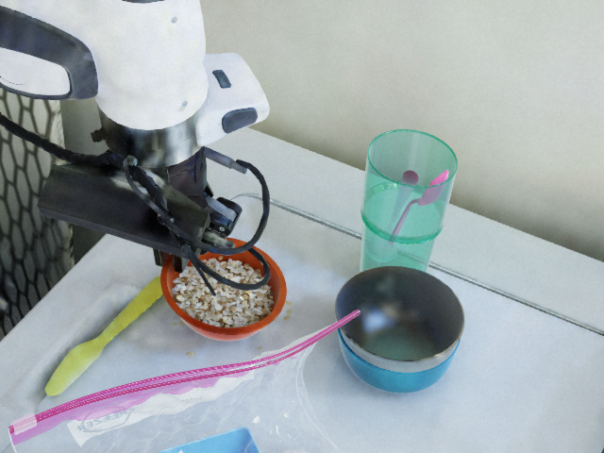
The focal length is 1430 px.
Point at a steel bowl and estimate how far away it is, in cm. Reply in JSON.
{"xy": [427, 310], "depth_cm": 128.6}
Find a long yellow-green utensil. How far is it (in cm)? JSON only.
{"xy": [72, 372], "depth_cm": 125.8}
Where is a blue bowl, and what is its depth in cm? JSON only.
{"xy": [396, 379], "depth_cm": 121.4}
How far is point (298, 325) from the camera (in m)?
1.303
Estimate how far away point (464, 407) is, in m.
1.239
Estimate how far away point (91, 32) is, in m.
1.016
